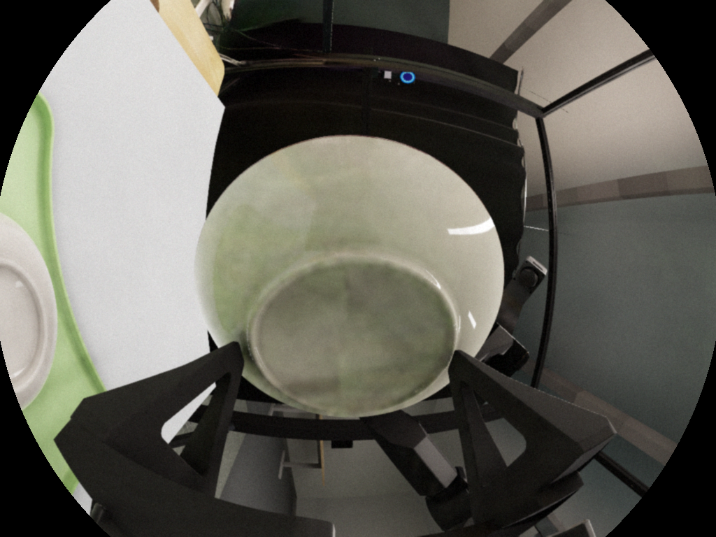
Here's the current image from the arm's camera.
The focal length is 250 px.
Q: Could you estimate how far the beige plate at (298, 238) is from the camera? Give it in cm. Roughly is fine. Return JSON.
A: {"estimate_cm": 9}
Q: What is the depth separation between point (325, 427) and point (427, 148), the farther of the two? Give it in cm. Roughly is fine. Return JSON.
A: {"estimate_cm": 24}
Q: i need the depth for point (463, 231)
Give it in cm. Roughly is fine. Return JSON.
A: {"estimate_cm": 10}
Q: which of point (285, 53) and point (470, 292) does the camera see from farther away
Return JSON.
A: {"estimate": "point (285, 53)"}
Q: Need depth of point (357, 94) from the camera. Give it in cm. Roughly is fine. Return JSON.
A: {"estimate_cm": 129}
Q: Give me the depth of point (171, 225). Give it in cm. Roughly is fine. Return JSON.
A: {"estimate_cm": 26}
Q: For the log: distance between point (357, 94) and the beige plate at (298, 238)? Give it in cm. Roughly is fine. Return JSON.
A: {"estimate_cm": 160}
